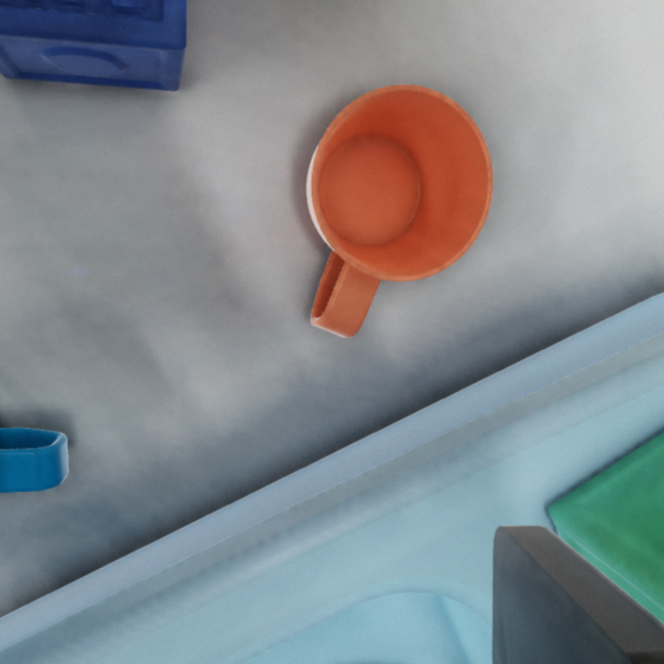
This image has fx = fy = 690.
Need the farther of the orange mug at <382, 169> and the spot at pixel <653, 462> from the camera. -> Of the orange mug at <382, 169> and the spot at pixel <653, 462>, the one with the larger depth is the orange mug at <382, 169>.
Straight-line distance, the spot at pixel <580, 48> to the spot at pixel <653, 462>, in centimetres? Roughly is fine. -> distance from the spot at pixel <580, 48> to the spot at pixel <653, 462> is roughly 16 cm
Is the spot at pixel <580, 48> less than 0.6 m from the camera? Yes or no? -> yes
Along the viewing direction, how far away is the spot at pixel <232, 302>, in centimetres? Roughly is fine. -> The z-distance from the camera to the spot at pixel <232, 302> is 23 cm.
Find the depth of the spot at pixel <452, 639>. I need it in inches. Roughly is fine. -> The range from the camera to the spot at pixel <452, 639> is 9 in.
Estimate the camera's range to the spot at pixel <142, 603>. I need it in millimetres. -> The camera sees the spot at pixel <142, 603> at a depth of 143 mm.
